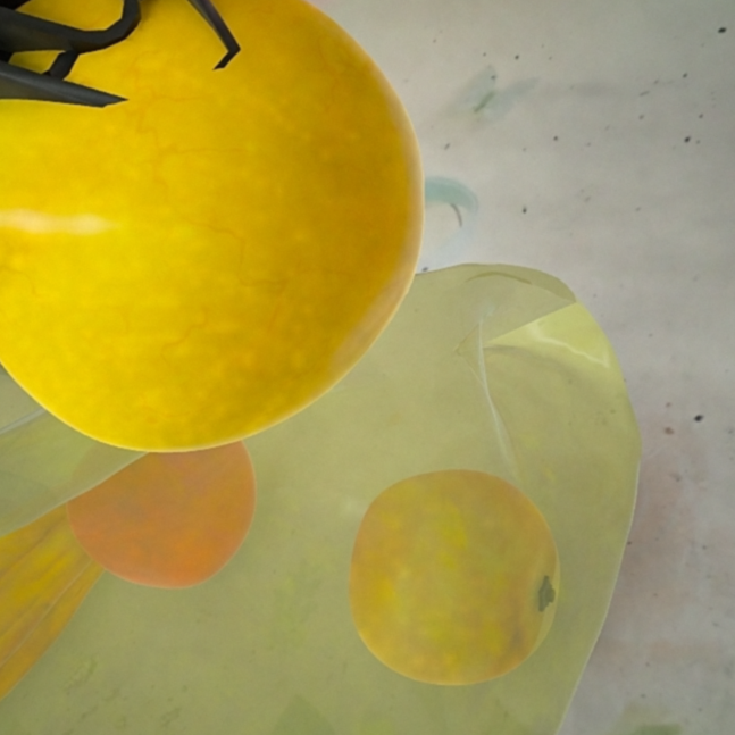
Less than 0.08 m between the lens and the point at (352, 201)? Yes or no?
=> no
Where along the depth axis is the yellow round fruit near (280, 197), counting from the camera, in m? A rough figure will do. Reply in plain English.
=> Roughly 0.11 m.
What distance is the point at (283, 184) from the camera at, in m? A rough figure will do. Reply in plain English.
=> About 0.11 m from the camera.
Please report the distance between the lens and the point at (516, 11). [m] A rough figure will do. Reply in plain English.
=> Roughly 0.51 m from the viewpoint.
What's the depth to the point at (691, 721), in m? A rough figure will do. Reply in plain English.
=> Somewhere near 0.27 m.
